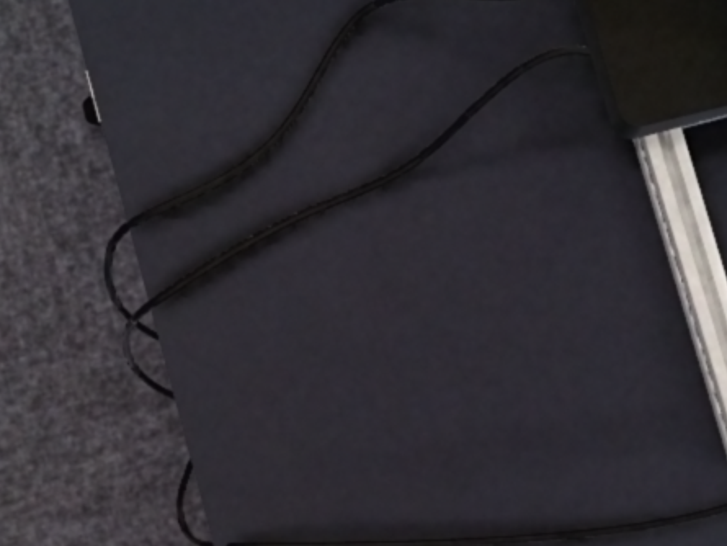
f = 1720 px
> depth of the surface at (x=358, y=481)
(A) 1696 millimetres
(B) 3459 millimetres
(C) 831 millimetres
(C) 831 millimetres
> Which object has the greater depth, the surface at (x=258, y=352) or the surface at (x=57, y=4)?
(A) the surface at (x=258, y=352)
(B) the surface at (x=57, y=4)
(B) the surface at (x=57, y=4)
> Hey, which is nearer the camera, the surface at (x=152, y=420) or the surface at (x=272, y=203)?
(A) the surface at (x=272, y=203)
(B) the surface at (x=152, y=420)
(A) the surface at (x=272, y=203)
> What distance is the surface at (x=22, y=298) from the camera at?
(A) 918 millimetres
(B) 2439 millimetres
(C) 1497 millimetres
(C) 1497 millimetres
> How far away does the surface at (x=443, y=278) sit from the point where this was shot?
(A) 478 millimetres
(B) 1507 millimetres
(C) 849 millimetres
(C) 849 millimetres
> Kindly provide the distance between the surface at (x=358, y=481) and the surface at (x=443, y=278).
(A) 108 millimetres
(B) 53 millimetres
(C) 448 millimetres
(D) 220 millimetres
(A) 108 millimetres
